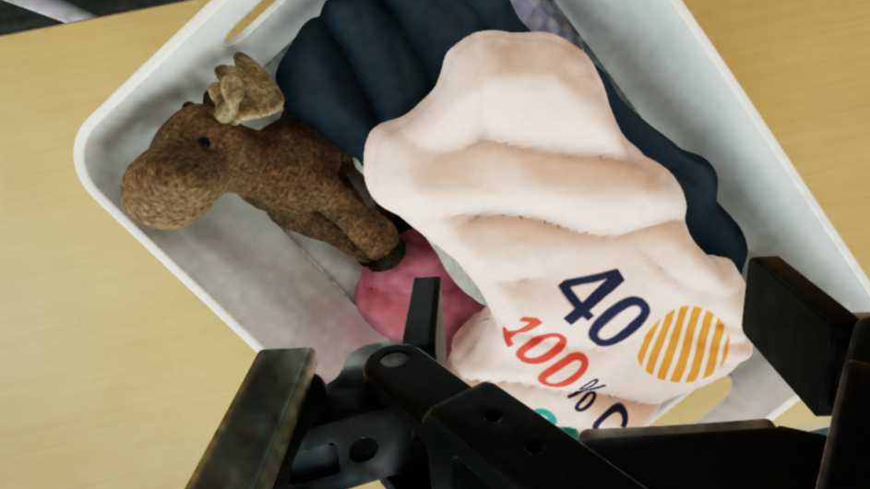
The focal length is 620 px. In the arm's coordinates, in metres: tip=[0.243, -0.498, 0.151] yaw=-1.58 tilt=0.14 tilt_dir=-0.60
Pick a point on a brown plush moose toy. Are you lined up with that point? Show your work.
Brown plush moose toy: pixel (166, 197)
Spot straight below the gripper: (509, 198)
Offset right in the image ≈ -0.165 m
Offset up in the image ≈ 0.012 m
Image right, in the arm's axes = (cos(yaw), sin(yaw)) = (cos(-1.58), sin(-1.58)) = (-0.009, -1.000)
Image up, in the arm's axes = (-sin(yaw), cos(yaw)) = (1.000, -0.009)
Move = offset right × image right + offset up × image up = -0.165 × (-0.009, -1.000) + 0.012 × (1.000, -0.009) = (0.013, 0.165) m
Goal = tip + move = (0.243, -0.498) + (0.013, 0.165) = (0.256, -0.333) m
Distance to move = √(0.013² + 0.165²) = 0.166 m
Lined up (within 0.02 m)? 0.166 ≥ 0.02, so no
